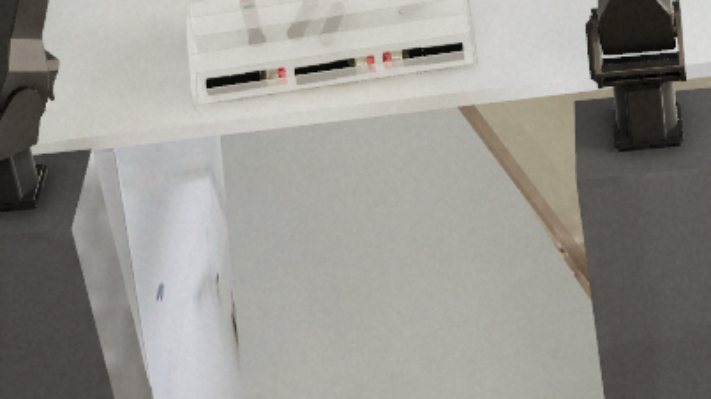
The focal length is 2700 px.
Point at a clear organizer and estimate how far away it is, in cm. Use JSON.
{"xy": [357, 29], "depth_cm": 271.4}
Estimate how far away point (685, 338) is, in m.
2.606
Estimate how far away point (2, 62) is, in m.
2.531
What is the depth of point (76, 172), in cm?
264.0
